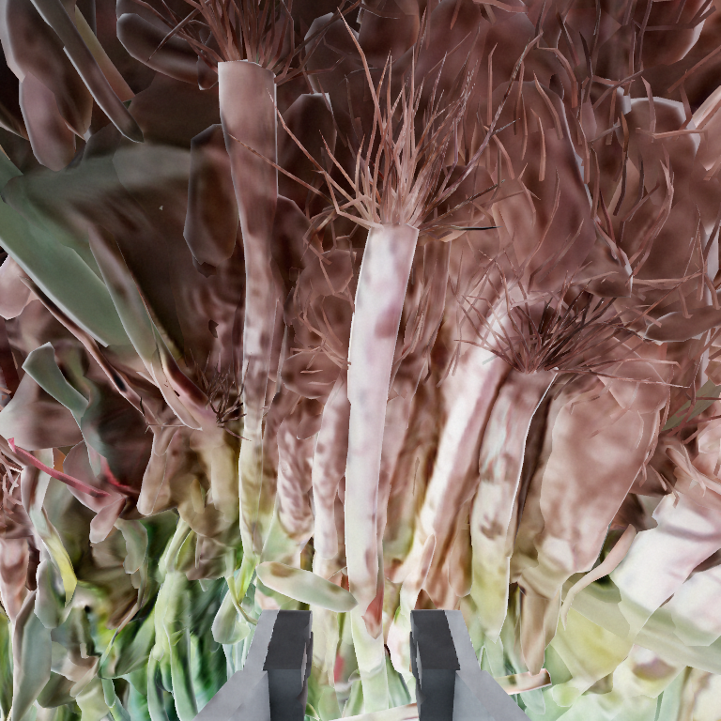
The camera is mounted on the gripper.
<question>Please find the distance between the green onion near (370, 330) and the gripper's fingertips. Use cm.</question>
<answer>9.7</answer>
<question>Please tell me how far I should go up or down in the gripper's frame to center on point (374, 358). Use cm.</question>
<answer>7.5 up</answer>
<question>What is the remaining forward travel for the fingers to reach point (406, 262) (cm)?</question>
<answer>4.3</answer>
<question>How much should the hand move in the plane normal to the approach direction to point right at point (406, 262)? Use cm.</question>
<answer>1.7 to the right, 11.2 up</answer>
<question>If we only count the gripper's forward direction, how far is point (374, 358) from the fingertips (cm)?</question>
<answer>4.7</answer>
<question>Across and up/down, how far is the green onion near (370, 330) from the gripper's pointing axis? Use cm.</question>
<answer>0.4 to the right, 8.6 up</answer>
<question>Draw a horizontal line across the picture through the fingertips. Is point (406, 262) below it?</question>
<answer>no</answer>
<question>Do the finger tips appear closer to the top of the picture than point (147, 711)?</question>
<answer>yes</answer>
